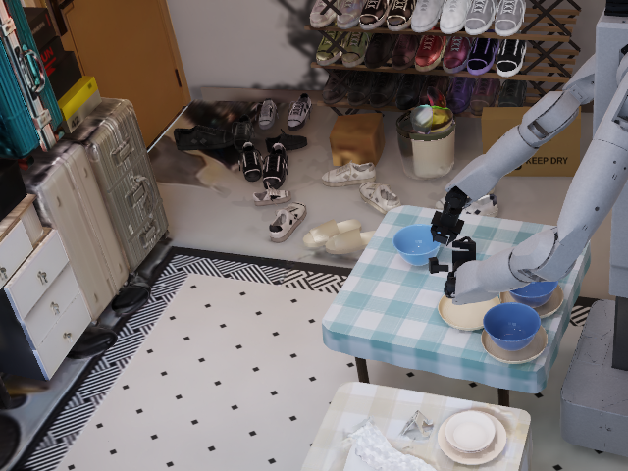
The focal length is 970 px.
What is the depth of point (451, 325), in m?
3.050
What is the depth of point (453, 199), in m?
3.098
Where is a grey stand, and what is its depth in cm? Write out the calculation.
Location: (416, 433)
Opposite edges: (413, 439), (424, 416)
Apparent size = √((424 − 413)² + (439 − 416)²) = 25 px
Actual size ≈ 7.6 cm
Depth = focal length × actual size ÷ apparent size = 970 × 7.6 ÷ 25 = 294.9 cm
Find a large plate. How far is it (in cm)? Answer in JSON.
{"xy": [473, 457], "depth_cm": 276.9}
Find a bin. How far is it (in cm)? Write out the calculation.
Location: (431, 148)
Opposite edges: (426, 105), (426, 179)
Apparent size = 179 − 105 = 74 px
Actual size ≈ 34.3 cm
Depth = focal length × actual size ÷ apparent size = 970 × 34.3 ÷ 74 = 449.6 cm
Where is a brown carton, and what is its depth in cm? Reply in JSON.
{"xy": [353, 143], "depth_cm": 455.8}
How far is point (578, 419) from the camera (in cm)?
303.5
